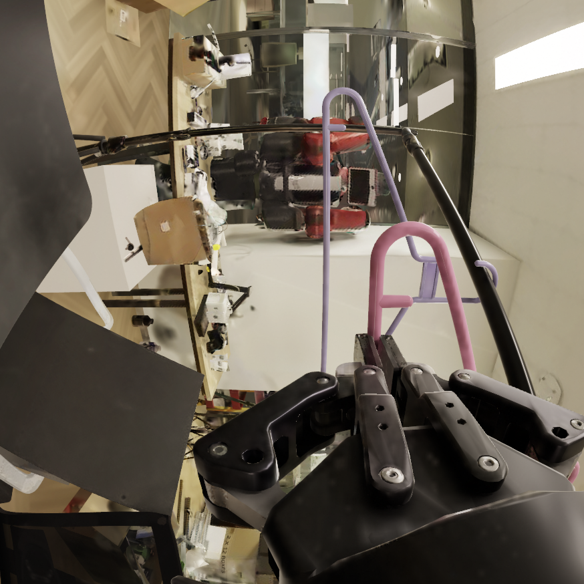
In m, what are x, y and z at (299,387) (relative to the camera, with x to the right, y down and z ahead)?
(0.002, 0.033, 0.117)

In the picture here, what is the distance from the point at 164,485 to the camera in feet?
2.263

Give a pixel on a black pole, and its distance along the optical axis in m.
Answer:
(482, 288), 0.339 m

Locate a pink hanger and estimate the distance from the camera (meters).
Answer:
(464, 346), 0.163 meters

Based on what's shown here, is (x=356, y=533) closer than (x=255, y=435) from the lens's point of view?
Yes

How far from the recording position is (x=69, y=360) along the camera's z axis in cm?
76.9

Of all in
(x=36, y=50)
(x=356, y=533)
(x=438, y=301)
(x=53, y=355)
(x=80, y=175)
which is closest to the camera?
(x=356, y=533)

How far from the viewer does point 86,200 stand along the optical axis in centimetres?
73.4

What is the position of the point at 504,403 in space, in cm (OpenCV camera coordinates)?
(7.3, 3.8, 10.1)

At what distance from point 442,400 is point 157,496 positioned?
2.606ft

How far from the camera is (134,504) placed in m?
0.619

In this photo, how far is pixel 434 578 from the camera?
0.099 ft

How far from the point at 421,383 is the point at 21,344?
96.3 cm

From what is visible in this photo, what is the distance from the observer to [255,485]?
0.079 metres

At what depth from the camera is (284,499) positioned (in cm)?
7.3

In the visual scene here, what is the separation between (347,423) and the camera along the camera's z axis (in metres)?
0.123

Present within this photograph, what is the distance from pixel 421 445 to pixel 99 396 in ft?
2.862

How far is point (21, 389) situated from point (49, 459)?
18.5cm

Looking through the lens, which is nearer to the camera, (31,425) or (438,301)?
(438,301)

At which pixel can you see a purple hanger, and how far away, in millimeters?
(329, 95), 279 millimeters
